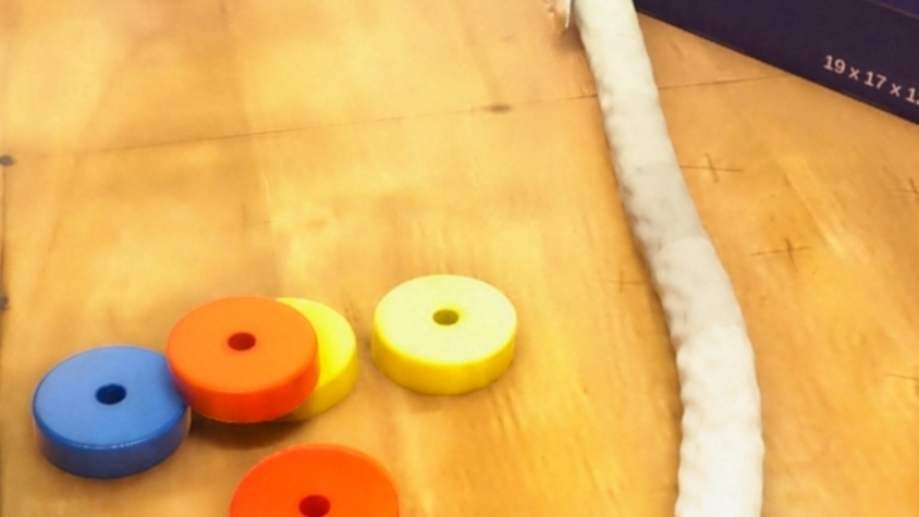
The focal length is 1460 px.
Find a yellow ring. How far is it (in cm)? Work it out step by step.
Position in the image: (452, 333)
Edges: (372, 335), (515, 335)
Apparent size = 515 - 372 = 143 px
Physical size ≈ 3.6 cm
Depth = focal length × physical size / apparent size = 1460 × 3.6 / 143 = 36.8 cm
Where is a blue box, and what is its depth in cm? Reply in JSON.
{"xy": [830, 56], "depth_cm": 45.9}
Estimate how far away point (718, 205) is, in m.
0.422
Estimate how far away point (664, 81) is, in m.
0.470
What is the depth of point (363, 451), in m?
0.349
